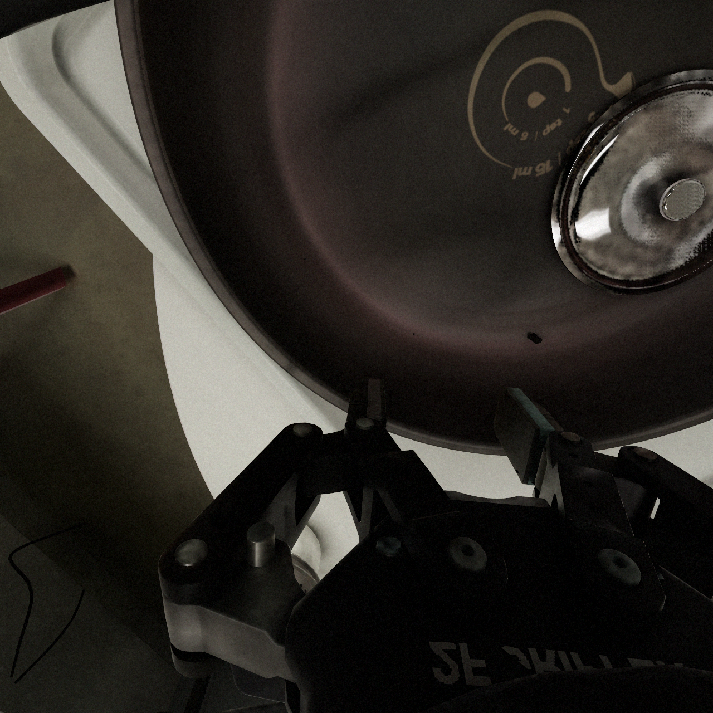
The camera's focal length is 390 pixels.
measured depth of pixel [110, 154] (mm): 183
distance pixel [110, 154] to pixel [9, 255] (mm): 1127
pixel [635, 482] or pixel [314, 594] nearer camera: pixel [314, 594]
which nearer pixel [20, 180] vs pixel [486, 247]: pixel [486, 247]
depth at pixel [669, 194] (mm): 166
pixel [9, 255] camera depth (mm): 990
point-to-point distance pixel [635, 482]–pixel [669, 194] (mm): 131
